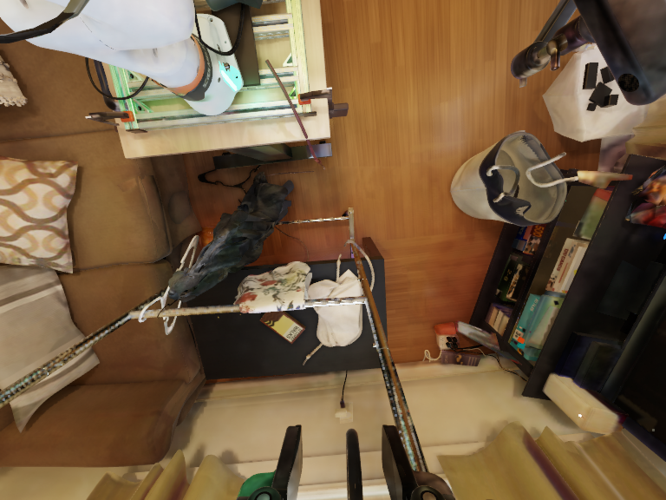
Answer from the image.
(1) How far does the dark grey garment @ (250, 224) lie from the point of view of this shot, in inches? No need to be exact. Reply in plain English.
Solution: The range from the camera to the dark grey garment @ (250, 224) is 39 inches.
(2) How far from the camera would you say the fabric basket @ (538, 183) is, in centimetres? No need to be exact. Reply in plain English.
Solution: From the lens, the fabric basket @ (538, 183) is about 119 centimetres away.
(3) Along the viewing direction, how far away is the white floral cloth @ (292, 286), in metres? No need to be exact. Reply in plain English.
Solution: Measured from the camera, the white floral cloth @ (292, 286) is 0.82 metres away.
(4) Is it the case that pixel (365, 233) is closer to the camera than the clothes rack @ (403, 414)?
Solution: no
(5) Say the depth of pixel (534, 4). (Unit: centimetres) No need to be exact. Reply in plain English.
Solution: Pixel (534, 4) sits 127 centimetres from the camera.
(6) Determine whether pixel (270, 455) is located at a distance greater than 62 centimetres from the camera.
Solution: yes
